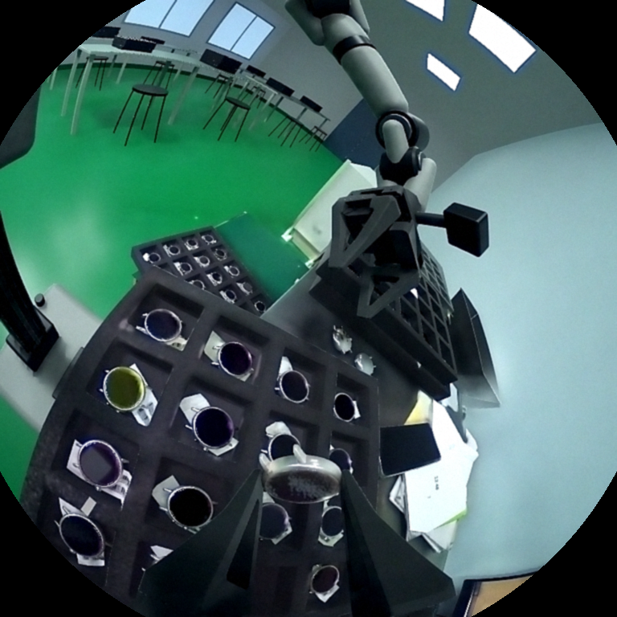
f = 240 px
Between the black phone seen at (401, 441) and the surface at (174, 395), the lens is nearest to the surface at (174, 395).
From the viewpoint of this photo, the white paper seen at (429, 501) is 27.5cm away.
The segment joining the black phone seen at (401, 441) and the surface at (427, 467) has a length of 9.4cm.
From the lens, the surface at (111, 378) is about 14.6cm away.
